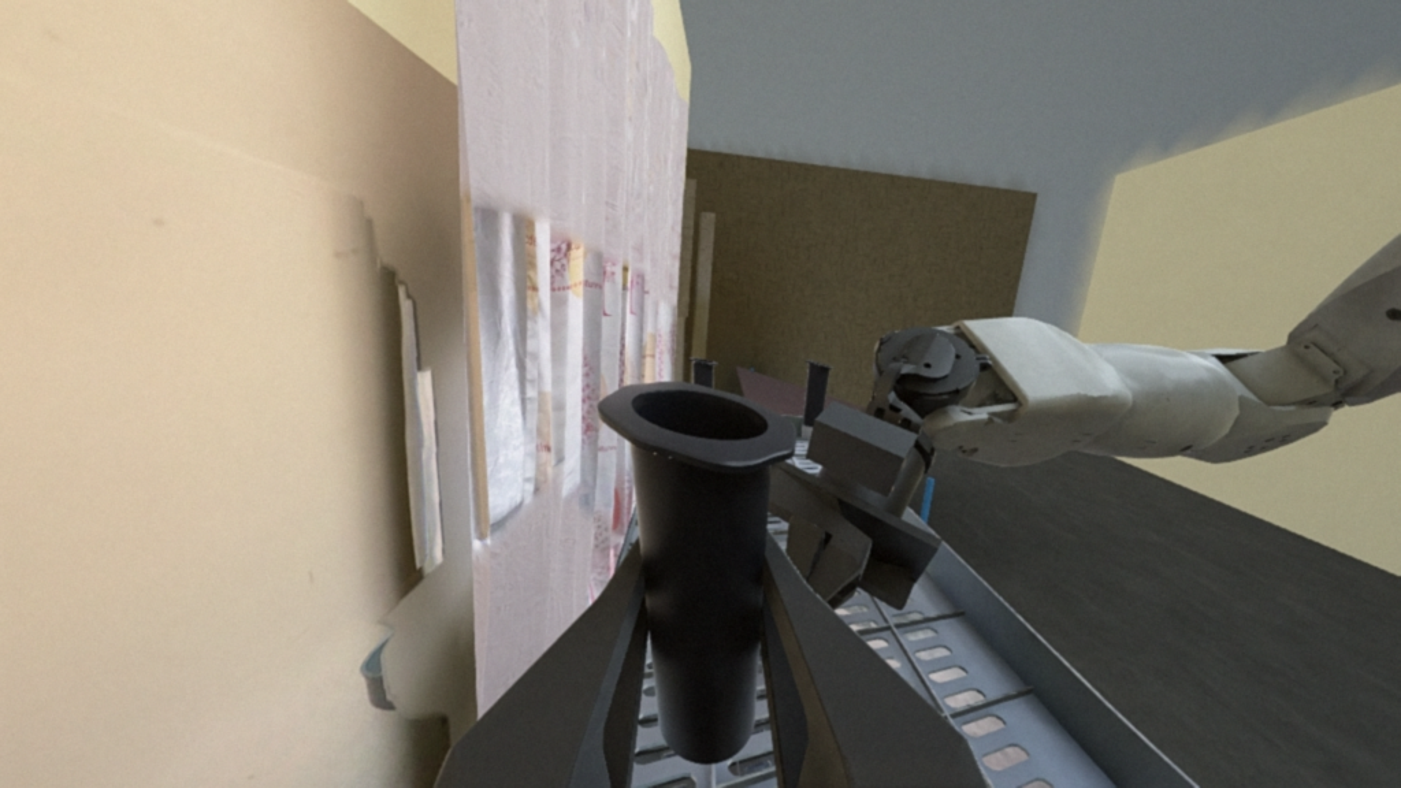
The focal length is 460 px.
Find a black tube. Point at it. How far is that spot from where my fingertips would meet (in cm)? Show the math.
Where the fingertips would meet: pixel (702, 542), depth ≈ 14.0 cm
Black tube: pixel (698, 449), depth ≈ 8.9 cm
Ahead = object depth - fingertip depth = 8.9 - 14.0 = -5.1 cm
Right of the fingertips ≈ -0.1 cm
Down from the fingertips ≈ -3.5 cm
Straight-line distance = √(ahead² + right² + down²) = √((-5.1)² + (-0.1)² + (-3.5)²) = 6.2 cm
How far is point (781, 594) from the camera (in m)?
0.100
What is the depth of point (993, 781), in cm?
21.0
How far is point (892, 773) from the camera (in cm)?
6.1
